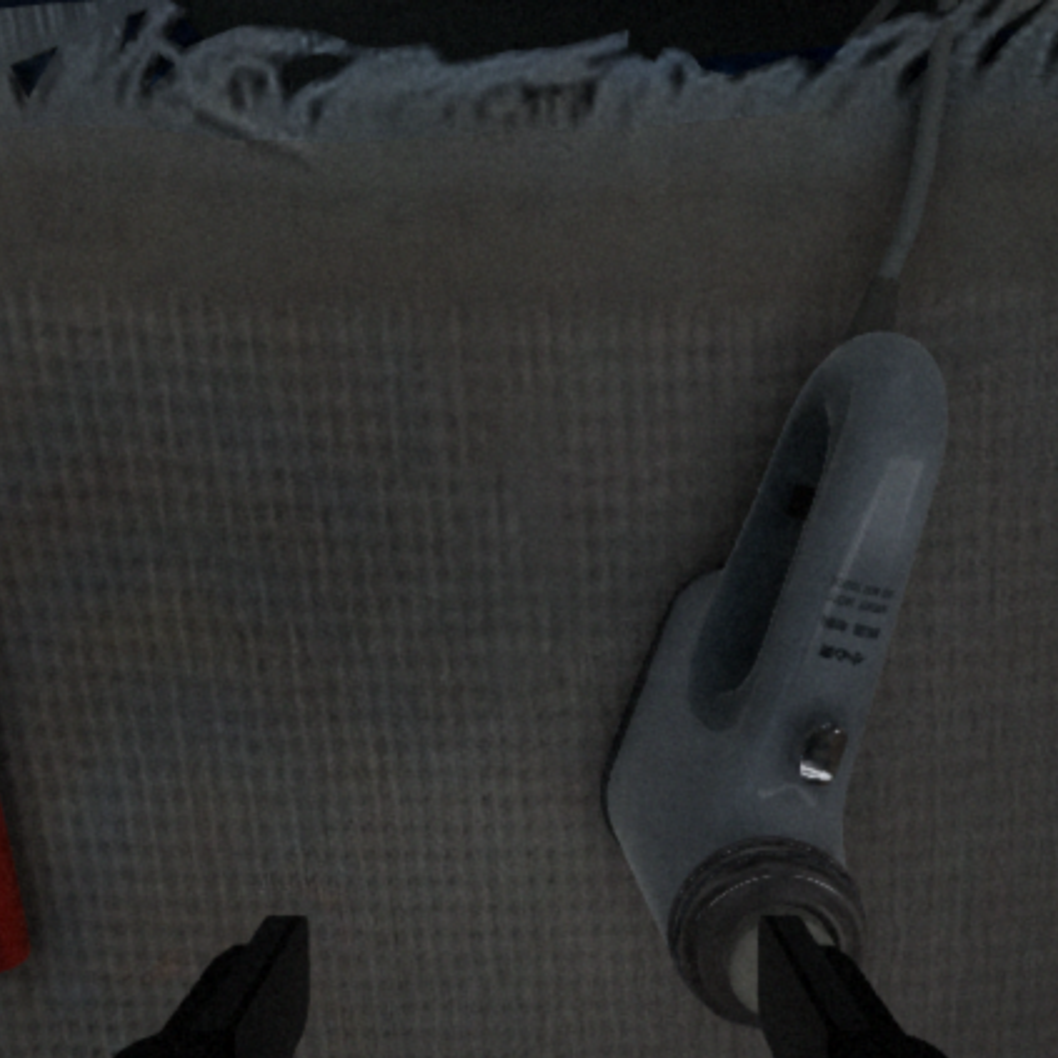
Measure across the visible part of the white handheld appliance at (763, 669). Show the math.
True span ≈ 19.1 cm
Opposite edges: (711, 1012), (809, 378)
Span in the image = √((809 − 711)² + (1012 − 378)²) = 642 px
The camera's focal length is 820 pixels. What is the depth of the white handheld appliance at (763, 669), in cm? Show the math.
Depth = focal length × true span ÷ span in the image = 820 × 19.1 ÷ 642 = 24.4 cm
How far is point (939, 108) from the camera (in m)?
0.267
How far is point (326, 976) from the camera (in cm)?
33.4
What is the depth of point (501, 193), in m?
0.285
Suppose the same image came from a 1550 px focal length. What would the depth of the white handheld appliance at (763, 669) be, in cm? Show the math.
Depth = focal length × true span ÷ span in the image = 1550 × 19.1 ÷ 642 = 46.1 cm
